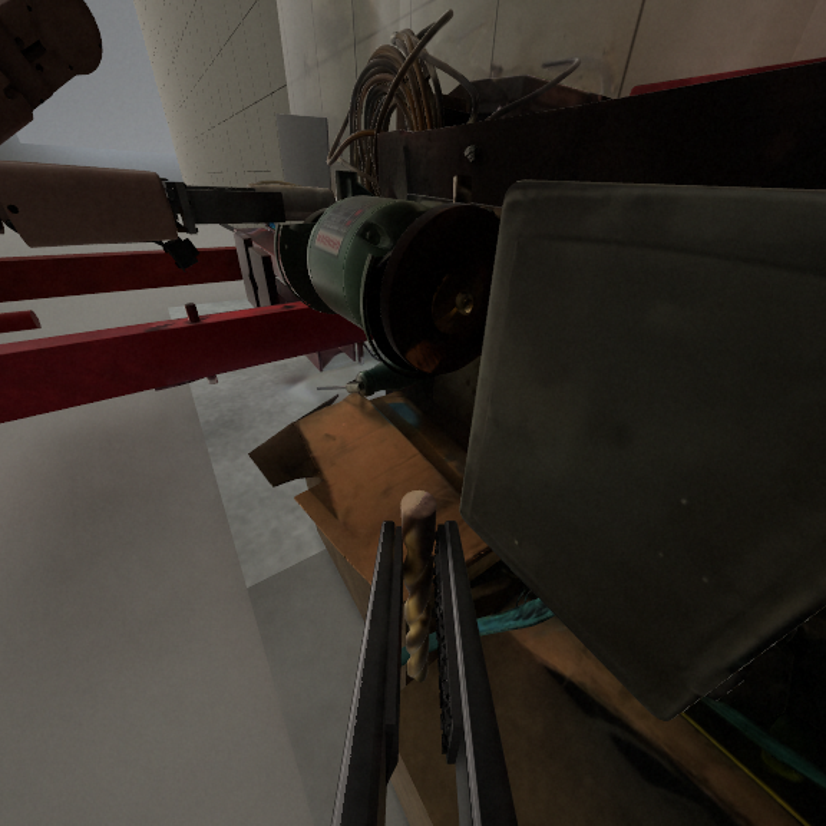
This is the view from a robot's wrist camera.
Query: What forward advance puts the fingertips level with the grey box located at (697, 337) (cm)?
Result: 2.1
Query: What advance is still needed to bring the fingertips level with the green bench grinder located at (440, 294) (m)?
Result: 0.248
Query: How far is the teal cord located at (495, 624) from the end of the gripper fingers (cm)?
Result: 29.9
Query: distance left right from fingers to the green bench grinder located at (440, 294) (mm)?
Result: right 23
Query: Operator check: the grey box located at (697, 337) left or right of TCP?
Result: right
